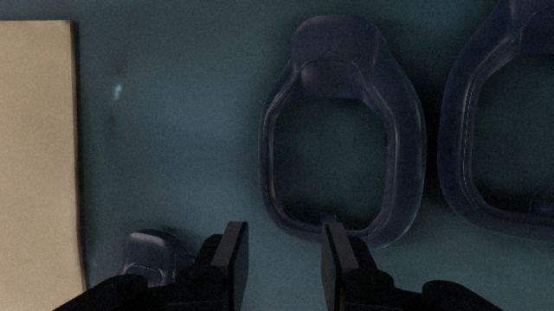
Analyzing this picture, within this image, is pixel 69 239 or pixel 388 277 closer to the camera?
pixel 388 277

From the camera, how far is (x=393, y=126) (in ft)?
0.642

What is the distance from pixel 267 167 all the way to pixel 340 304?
4.56 inches

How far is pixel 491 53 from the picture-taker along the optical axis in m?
0.174

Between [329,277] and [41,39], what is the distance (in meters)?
0.285

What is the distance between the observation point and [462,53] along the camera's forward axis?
0.192 metres

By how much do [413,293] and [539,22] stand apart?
0.123 meters

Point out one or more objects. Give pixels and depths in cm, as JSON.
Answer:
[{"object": "dark blue housing", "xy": [360, 51], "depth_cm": 20.1}]

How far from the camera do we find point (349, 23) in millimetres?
203

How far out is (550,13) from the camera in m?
0.166

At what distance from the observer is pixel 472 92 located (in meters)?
0.179

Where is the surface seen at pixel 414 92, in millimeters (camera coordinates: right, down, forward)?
(67, -31, 210)

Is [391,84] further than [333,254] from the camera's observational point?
Yes

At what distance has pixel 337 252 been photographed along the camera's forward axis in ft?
0.423

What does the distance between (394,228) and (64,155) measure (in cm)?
25.1

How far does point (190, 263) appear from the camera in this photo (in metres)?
0.288

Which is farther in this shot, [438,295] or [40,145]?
[40,145]

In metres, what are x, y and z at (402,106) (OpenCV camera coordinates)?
(0.058, -0.023, 0.198)
